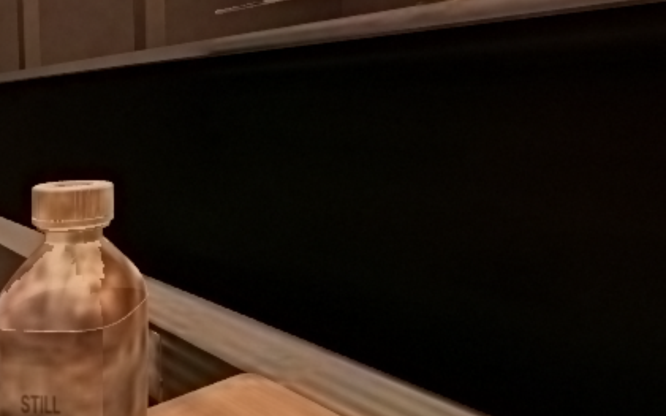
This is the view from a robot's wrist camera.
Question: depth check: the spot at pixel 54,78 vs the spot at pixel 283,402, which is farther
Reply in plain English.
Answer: Between the spot at pixel 283,402 and the spot at pixel 54,78, the one that lies farther from the camera is the spot at pixel 54,78.

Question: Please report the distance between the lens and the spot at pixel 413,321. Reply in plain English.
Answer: Relative to the camera, the spot at pixel 413,321 sits at a depth of 0.680 metres.

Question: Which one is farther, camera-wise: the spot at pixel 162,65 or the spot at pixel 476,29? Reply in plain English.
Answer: As for the spot at pixel 162,65 and the spot at pixel 476,29, the farther away is the spot at pixel 162,65.

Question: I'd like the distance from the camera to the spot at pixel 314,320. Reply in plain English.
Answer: The range from the camera to the spot at pixel 314,320 is 0.799 metres.

